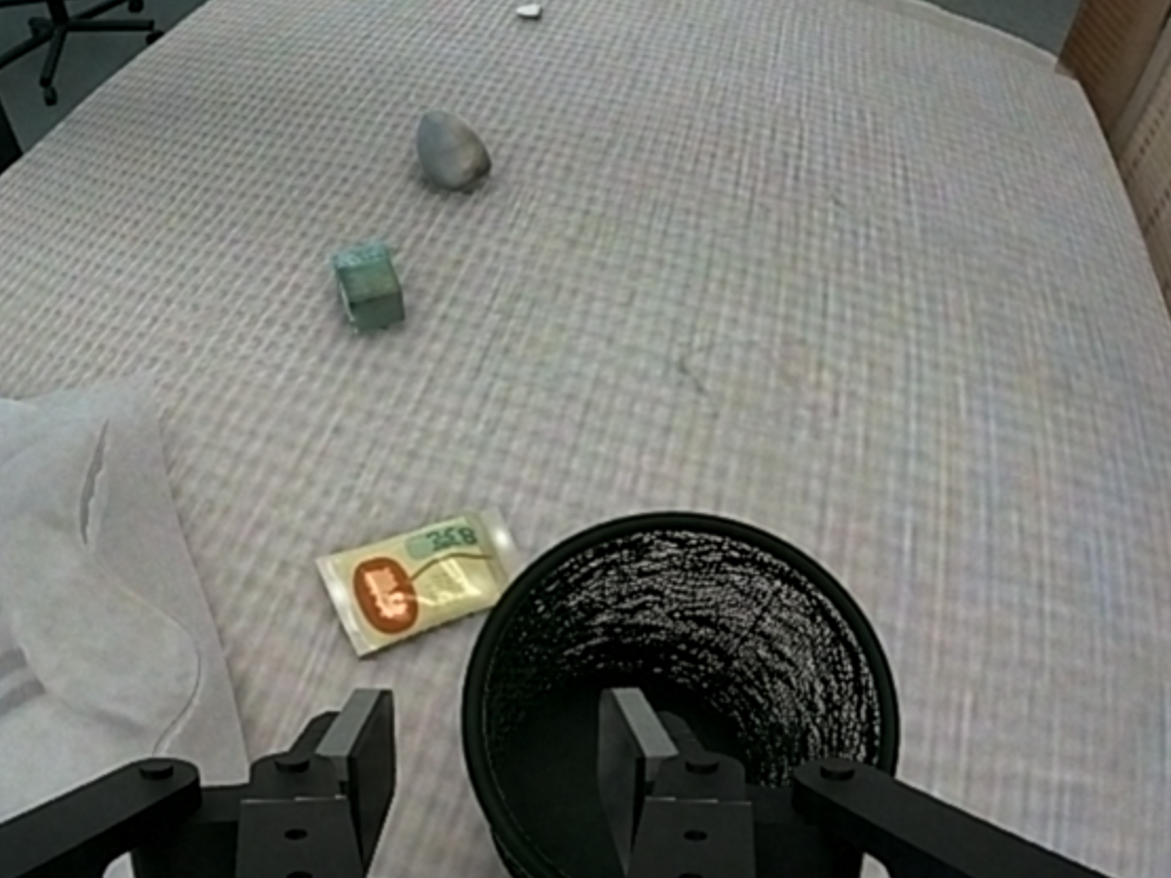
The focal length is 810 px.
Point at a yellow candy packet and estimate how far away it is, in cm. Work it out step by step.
Pixel: (380, 577)
Endpoints: (335, 608), (512, 541)
Apparent size = √((512 − 335)² + (608 − 541)²) = 189 px
Actual size ≈ 6.5 cm
Distance from the camera = focal length × actual size ÷ apparent size = 810 × 6.5 ÷ 189 = 27.9 cm
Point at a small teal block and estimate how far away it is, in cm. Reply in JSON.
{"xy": [370, 298], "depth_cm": 32.2}
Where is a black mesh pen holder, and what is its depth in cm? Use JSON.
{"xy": [555, 790], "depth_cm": 22.8}
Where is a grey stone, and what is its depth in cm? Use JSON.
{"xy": [446, 153], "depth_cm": 37.1}
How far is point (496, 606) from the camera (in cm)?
16.2
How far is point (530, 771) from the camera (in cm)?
23.2
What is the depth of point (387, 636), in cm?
25.5
